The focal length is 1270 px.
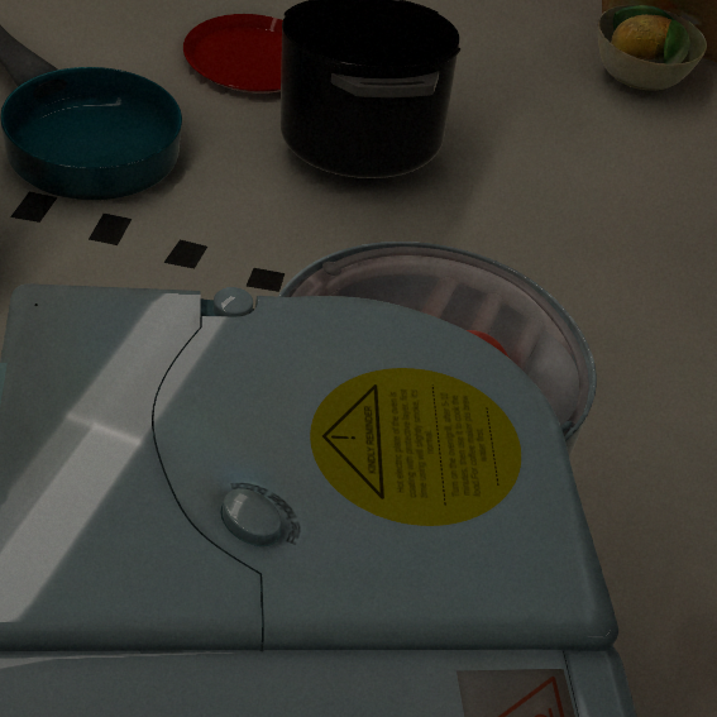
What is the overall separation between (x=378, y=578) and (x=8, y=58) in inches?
23.75

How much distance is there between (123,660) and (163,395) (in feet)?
0.296

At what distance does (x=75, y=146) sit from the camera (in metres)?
0.811

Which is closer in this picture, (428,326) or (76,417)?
(76,417)

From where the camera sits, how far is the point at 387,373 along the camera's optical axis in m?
0.408

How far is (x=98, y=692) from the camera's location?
320mm

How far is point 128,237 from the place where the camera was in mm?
758

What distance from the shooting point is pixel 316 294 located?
0.457 metres

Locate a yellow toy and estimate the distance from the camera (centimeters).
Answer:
[665,34], 92.3 centimeters

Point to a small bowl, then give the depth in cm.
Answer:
[641, 72], 92.0 cm

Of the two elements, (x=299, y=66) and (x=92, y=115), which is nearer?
(x=299, y=66)

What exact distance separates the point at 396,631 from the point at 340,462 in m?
0.060

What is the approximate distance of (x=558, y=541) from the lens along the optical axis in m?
0.368

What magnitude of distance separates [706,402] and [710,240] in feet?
0.502

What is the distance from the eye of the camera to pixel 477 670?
1.113 ft

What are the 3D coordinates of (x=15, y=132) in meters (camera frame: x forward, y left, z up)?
(0.809, 0.219, 0.145)

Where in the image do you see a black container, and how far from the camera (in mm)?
[366, 118], 771 mm

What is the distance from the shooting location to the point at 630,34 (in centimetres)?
91.1

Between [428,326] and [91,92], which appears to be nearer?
[428,326]

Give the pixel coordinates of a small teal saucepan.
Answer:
(52,140)

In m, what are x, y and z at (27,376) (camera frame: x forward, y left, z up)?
(0.386, 0.101, -0.005)

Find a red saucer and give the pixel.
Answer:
(216, 51)
